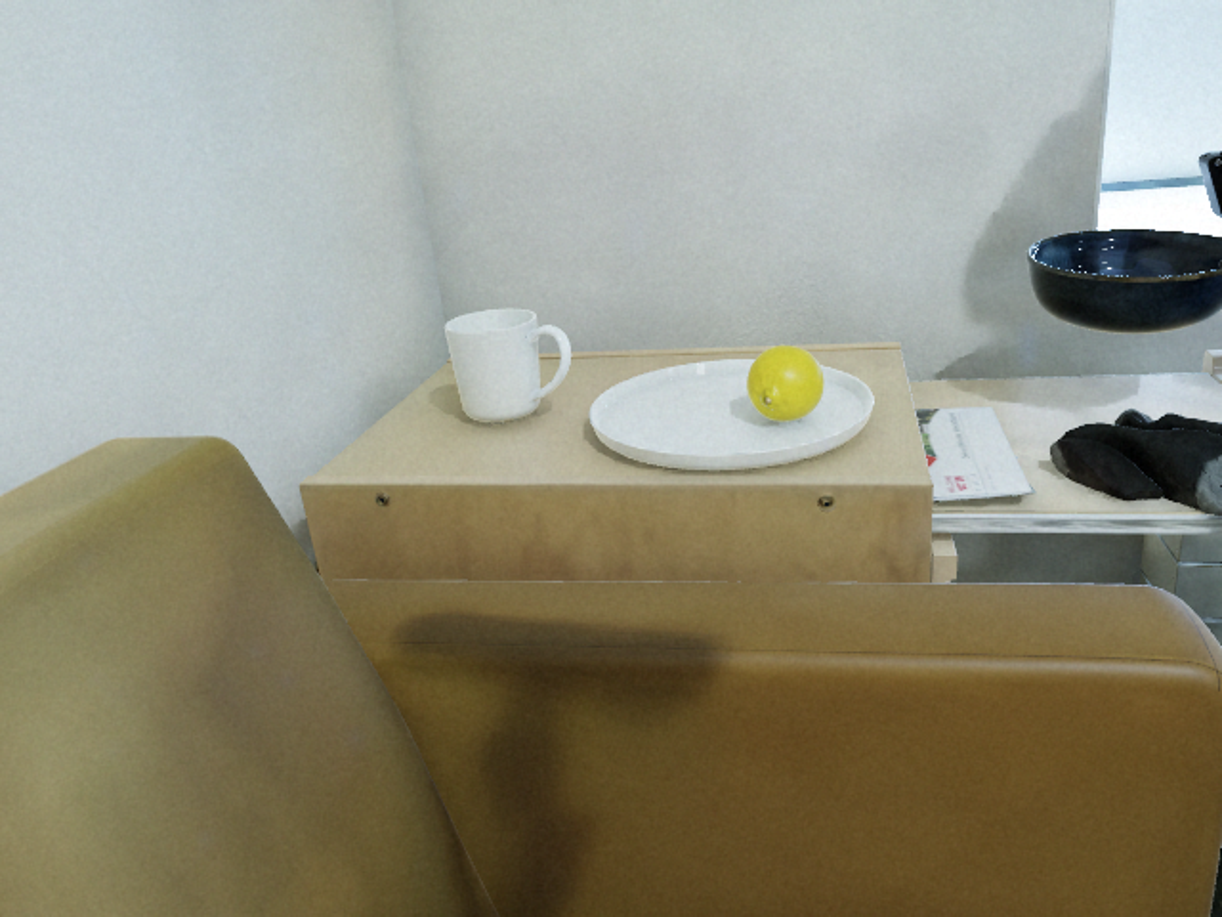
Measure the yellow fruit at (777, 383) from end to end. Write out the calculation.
Actual size: about 6.9 cm
Edge pixels: (747, 383), (824, 383)
Size in pixels = 824 - 747 = 77 px
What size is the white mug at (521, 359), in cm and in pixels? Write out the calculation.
Actual size: about 12.0 cm
Edge pixels: (454, 375), (570, 349)
Size in pixels = sqrt((570 - 454)^2 + (375 - 349)^2) = 119 px
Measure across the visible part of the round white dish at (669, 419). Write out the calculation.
Actual size: about 26.1 cm
Edge pixels: (590, 414), (870, 414)
Size in pixels = 870 - 590 = 280 px
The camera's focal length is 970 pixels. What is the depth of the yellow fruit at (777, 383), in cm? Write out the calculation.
Depth = focal length * actual size / size in pixels = 970 * 6.9 / 77 = 86.9 cm
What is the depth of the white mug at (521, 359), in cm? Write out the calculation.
Depth = focal length * actual size / size in pixels = 970 * 12.0 / 119 = 97.8 cm
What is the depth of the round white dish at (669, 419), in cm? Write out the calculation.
Depth = focal length * actual size / size in pixels = 970 * 26.1 / 280 = 90.4 cm
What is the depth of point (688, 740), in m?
0.66
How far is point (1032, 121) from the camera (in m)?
1.07
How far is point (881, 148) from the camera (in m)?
1.12
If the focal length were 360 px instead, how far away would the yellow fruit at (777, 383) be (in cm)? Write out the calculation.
Depth = focal length * actual size / size in pixels = 360 * 6.9 / 77 = 32.3 cm
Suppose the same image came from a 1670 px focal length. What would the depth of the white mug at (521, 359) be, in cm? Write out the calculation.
Depth = focal length * actual size / size in pixels = 1670 * 12.0 / 119 = 168.4 cm
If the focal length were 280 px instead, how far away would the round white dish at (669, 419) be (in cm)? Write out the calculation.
Depth = focal length * actual size / size in pixels = 280 * 26.1 / 280 = 26.1 cm
